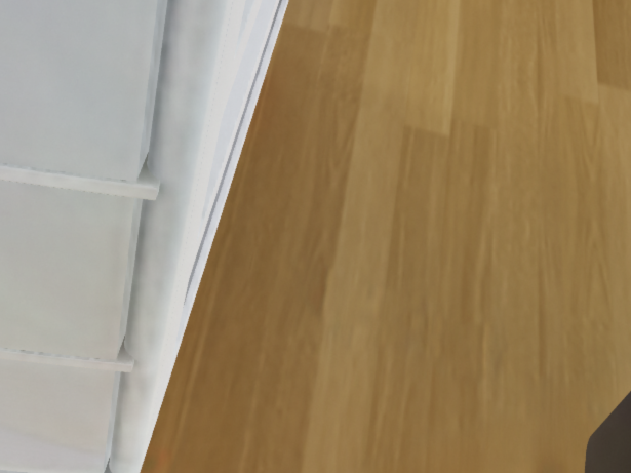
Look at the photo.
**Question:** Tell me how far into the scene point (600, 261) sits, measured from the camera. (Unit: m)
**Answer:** 0.536

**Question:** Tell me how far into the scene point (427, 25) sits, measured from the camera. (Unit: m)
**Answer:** 0.627

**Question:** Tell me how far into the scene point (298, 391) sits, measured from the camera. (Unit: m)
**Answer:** 0.448

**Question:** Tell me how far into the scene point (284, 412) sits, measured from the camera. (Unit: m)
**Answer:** 0.440

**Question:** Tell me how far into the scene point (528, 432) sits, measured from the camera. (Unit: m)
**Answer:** 0.462

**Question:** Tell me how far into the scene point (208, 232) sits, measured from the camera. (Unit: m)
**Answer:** 0.402

